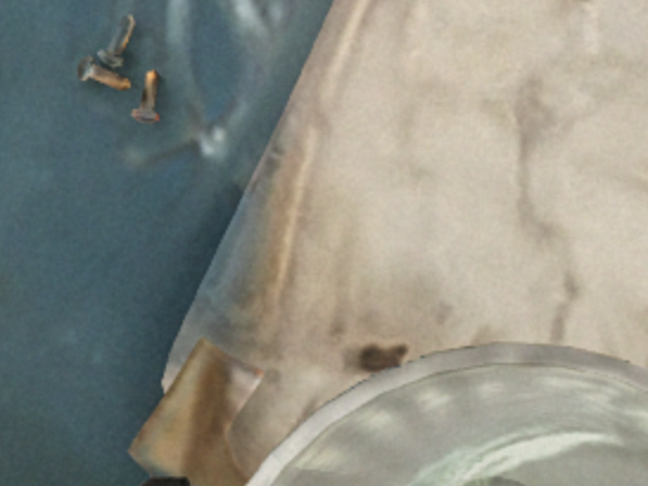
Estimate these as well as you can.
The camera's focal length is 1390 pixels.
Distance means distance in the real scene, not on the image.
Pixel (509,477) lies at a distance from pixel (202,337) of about 70 mm.
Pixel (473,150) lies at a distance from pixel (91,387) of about 70 mm.
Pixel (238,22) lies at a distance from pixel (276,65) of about 8 mm.
